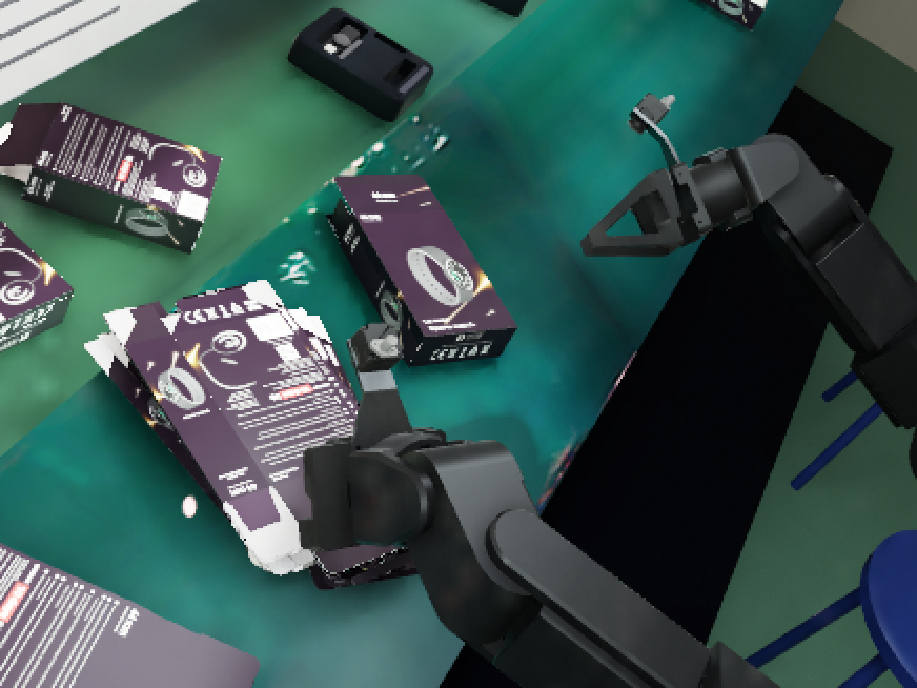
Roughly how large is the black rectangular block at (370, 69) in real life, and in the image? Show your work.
Actual size: about 14.5 cm
Opposite edges: (305, 29), (417, 98)
Apparent size = sqrt((417 - 305)^2 + (98 - 29)^2) = 132 px
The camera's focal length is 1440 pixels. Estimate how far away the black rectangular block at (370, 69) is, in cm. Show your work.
Distance = focal length * actual size / apparent size = 1440 * 14.5 / 132 = 158.2 cm
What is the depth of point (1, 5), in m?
0.621
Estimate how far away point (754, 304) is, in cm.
298.9
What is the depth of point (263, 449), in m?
1.039
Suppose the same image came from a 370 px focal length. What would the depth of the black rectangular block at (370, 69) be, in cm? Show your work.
Distance = focal length * actual size / apparent size = 370 * 14.5 / 132 = 40.6 cm
